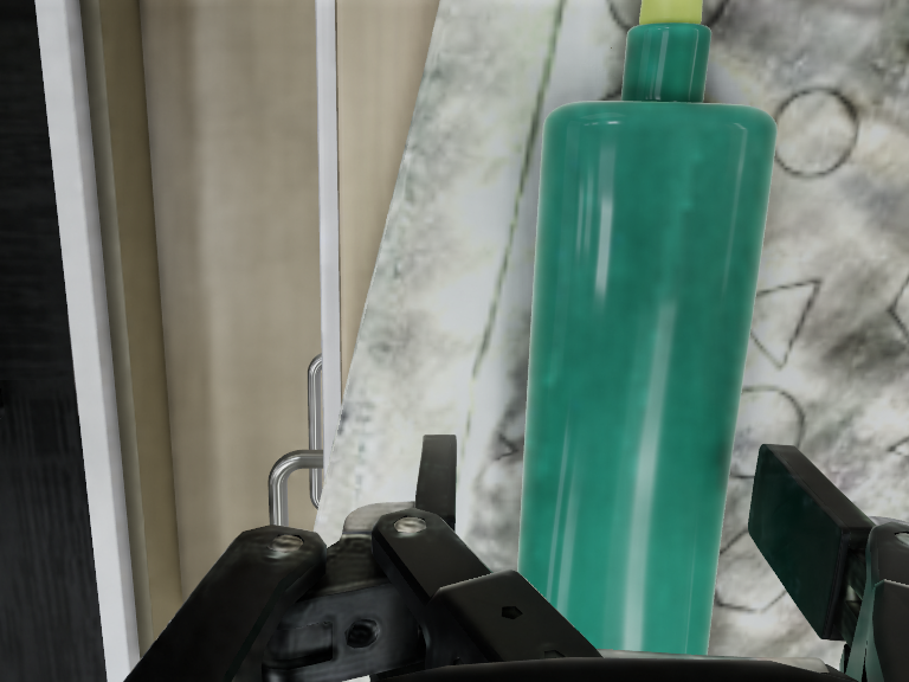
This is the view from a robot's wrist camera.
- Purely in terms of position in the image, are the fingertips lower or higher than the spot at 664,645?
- higher
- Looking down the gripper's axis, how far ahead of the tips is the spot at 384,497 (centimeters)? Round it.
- 2 centimeters
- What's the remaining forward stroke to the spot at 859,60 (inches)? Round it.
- 1 inch
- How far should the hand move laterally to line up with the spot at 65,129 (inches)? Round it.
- 11 inches left
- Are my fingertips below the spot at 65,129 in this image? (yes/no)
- yes
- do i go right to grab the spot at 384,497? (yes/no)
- no
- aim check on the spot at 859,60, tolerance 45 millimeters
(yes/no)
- no
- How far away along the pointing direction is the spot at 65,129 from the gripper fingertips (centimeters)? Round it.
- 33 centimeters
